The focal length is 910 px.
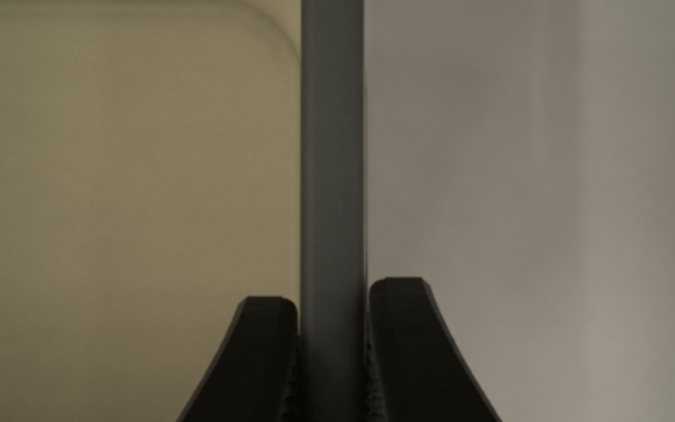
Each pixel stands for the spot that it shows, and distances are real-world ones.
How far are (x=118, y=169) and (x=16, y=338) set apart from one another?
0.066m

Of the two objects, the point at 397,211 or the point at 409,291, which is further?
the point at 397,211

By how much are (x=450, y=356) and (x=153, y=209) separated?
236 millimetres

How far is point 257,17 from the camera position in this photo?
0.311 metres

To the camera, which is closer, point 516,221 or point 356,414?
point 356,414

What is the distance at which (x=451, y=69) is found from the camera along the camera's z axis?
12.40 inches

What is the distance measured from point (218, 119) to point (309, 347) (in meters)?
0.221

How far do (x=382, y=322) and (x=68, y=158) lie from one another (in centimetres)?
24.1

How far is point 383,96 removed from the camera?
315 millimetres

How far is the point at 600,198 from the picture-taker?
0.312 metres

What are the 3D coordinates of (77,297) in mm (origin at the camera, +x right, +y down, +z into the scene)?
(-88, 29, 306)

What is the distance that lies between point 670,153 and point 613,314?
0.059 metres

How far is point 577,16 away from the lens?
31.6cm

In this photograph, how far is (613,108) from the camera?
314 millimetres

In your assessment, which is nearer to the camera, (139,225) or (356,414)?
(356,414)

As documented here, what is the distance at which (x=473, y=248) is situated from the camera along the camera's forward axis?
31.1 centimetres

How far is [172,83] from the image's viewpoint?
1.018ft

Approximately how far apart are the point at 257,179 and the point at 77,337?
0.263 feet

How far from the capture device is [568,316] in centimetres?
30.9

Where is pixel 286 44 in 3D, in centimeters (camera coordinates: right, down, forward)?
(-1.7, -5.7, 31.0)

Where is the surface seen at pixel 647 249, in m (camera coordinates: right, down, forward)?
(0.107, 0.013, 0.311)
